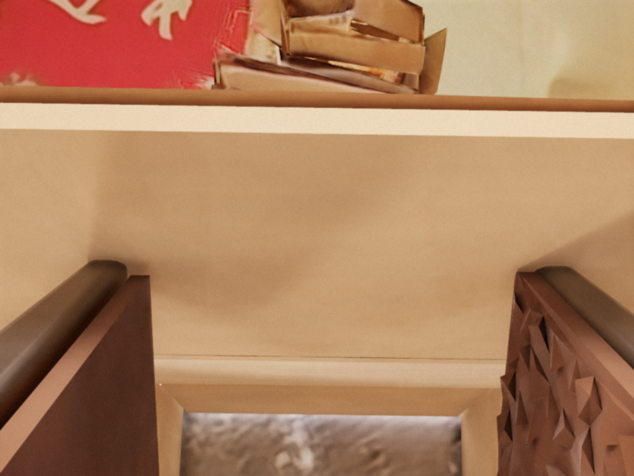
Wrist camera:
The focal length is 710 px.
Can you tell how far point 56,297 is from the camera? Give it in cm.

Close to 6.4 centimeters.

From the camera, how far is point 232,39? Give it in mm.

Depth: 1317 millimeters.

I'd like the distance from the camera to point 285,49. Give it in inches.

Maybe 45.9 inches.

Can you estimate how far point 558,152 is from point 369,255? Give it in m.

Best guess: 0.025 meters.

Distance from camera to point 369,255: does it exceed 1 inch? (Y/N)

Y

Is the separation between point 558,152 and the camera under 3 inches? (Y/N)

Y

